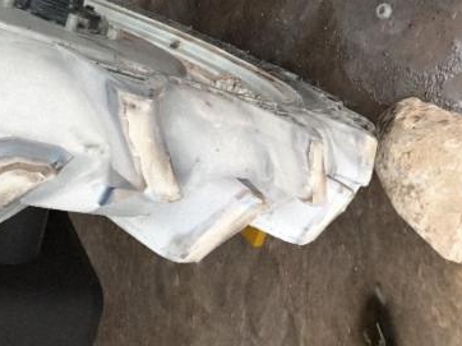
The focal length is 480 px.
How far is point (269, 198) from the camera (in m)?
0.413
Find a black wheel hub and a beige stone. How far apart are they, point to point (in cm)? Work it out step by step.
Black wheel hub: at (50, 8), depth ≈ 57.2 cm
Beige stone: at (446, 203), depth ≈ 55.2 cm
Gap in the image plane ≈ 52.0 cm
Depth gap = 57.2 - 55.2 = 2.0 cm
Straight-line distance = sqrt(gap in the image plane^2 + depth gap^2) = sqrt(52.0^2 + 2.0^2) = 52.0 cm
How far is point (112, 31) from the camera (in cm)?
62.0
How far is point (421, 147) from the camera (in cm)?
57.6
